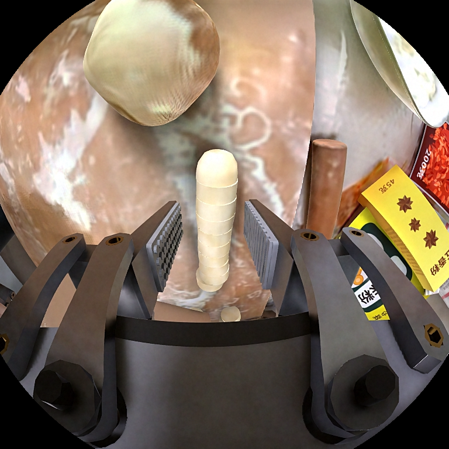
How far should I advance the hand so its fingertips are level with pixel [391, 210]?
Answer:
0.8 centimeters
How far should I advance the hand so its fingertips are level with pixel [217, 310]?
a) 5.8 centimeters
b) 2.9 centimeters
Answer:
a
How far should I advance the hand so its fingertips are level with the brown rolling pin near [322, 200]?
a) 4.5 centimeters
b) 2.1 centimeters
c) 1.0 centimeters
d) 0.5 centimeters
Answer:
b
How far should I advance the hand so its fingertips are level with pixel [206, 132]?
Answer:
0.8 centimeters
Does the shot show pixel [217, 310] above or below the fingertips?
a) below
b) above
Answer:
a
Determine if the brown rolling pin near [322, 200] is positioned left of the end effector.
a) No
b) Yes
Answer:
a
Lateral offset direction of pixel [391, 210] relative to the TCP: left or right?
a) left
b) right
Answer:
b
